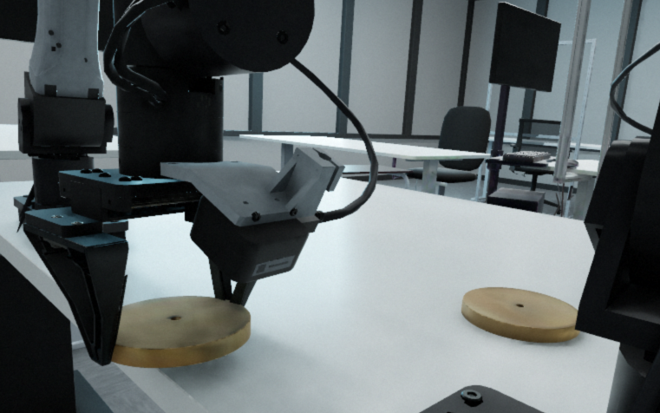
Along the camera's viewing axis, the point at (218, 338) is 11.1 inches out.
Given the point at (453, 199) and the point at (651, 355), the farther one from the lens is the point at (453, 199).
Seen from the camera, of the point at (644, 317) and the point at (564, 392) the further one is the point at (564, 392).
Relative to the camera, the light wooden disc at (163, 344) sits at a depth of 10.8 inches.
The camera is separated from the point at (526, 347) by 13.9 inches.
